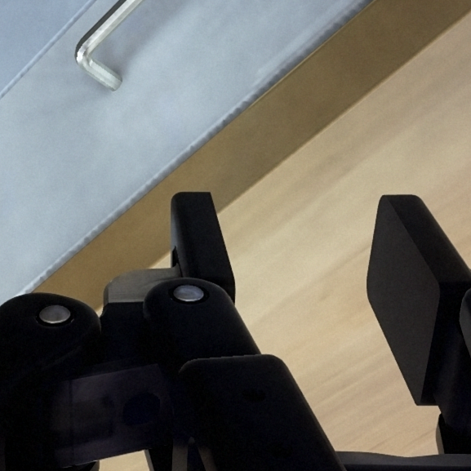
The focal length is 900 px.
required lateral move for the spot at pixel (53,56): left
jaw tips to the spot at pixel (53,56) forward along the gripper's axis (m): 0.32
remaining end effector advance to the spot at pixel (207,169) (m): 0.17
remaining stroke from fingertips to the spot at pixel (269,135) (m): 0.16
